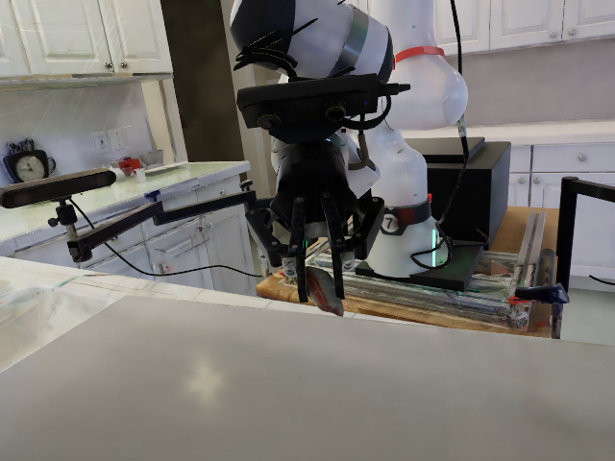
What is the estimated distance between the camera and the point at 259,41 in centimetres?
42.1

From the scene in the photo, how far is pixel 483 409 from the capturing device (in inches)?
7.69

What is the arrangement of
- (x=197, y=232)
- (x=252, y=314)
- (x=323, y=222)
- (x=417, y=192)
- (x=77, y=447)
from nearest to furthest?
(x=77, y=447), (x=252, y=314), (x=323, y=222), (x=417, y=192), (x=197, y=232)

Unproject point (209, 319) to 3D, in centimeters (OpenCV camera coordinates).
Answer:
(-6.9, 6.3, 30.4)

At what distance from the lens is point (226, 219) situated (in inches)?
90.52

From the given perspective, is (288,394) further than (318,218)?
No

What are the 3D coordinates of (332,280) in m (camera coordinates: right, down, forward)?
(0.021, 0.044, 0.374)

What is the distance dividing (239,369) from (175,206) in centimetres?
182.4

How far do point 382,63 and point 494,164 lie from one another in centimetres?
65.6

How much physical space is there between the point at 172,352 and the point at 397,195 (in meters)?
0.62

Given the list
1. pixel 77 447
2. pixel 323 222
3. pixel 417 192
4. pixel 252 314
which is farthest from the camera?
pixel 417 192

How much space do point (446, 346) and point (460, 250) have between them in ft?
2.43

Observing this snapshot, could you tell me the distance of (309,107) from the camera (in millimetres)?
410

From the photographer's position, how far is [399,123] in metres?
0.77

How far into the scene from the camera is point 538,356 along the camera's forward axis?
0.23 metres

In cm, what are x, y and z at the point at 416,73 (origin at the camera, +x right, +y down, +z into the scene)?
(18.4, -26.6, 72.3)

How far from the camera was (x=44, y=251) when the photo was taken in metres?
1.46

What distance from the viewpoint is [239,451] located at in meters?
0.19

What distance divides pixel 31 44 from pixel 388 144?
62.71 inches

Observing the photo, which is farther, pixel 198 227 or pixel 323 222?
pixel 198 227

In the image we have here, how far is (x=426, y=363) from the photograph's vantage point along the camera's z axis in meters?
0.23

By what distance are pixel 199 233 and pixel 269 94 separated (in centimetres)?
179.3

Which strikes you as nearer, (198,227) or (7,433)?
(7,433)
